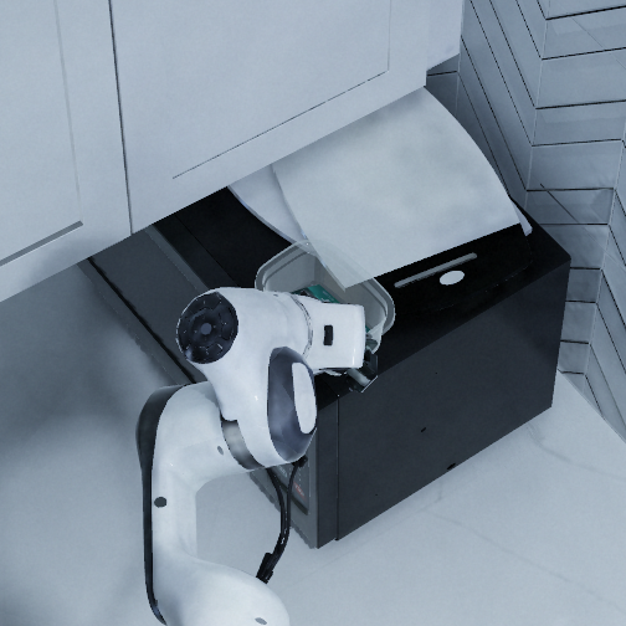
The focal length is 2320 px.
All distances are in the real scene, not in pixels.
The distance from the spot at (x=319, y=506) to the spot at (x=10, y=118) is two feet.
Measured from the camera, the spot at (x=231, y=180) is nine feet away.
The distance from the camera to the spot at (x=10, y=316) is ten feet.
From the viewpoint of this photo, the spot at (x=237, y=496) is ten feet away.
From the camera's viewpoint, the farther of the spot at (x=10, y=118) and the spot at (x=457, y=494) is the spot at (x=457, y=494).
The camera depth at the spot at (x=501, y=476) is ten feet.
